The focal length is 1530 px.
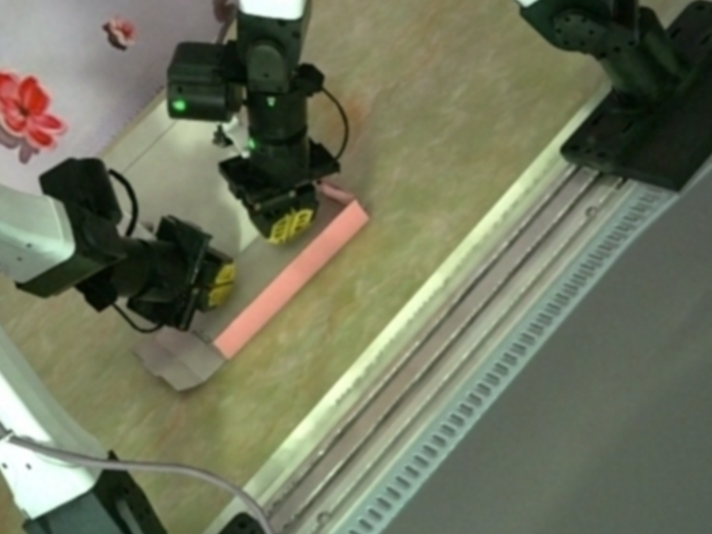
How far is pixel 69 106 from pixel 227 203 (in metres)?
0.422

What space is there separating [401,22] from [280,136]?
14.94 inches

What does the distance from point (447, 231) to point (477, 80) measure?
0.222 m

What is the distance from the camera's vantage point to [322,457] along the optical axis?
129.8 cm

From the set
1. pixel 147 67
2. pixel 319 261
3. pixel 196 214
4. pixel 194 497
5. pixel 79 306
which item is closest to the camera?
pixel 194 497

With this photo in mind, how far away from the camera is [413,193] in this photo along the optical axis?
1483 mm

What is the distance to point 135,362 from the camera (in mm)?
1554

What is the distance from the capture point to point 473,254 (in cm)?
139.5

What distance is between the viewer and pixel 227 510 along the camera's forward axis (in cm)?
131.3

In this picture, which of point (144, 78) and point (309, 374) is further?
point (144, 78)

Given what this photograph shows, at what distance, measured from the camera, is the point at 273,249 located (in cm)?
155.0

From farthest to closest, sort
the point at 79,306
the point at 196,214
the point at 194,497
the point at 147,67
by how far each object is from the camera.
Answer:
the point at 147,67 > the point at 79,306 > the point at 196,214 > the point at 194,497

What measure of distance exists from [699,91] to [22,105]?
2.953 ft

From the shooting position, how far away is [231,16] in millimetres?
1497

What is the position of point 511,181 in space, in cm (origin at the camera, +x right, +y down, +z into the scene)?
(14.3, -7.9, 140.6)

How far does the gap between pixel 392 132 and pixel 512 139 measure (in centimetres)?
17.3

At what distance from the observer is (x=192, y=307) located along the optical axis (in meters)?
1.463

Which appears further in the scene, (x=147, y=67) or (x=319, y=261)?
(x=147, y=67)

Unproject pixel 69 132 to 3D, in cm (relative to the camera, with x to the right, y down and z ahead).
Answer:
(-35.7, -16.8, 191.6)

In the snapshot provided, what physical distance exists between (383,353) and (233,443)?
0.512 ft

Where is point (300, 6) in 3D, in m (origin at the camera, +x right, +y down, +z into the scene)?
(-0.047, -0.224, 1.314)

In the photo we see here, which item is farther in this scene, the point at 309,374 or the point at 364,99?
the point at 364,99

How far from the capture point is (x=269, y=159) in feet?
4.702
